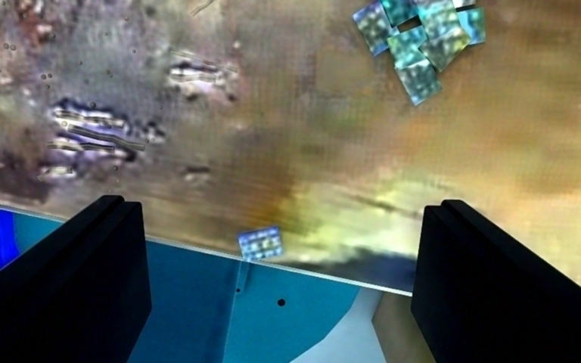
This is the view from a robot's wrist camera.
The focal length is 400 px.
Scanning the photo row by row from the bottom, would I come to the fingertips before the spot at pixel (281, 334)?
No
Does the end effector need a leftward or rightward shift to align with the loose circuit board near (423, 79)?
Right
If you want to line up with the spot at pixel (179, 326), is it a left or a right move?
Left
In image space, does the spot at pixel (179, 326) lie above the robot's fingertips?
No
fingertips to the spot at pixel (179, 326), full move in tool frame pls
7.1 centimeters left, 14.8 centimeters down, 17.0 centimeters forward
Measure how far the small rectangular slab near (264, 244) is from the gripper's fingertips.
2.6 centimeters
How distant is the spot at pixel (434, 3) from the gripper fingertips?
6.1 centimeters
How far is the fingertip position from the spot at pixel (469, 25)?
6.5 centimeters
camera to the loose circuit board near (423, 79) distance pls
9.1 centimeters
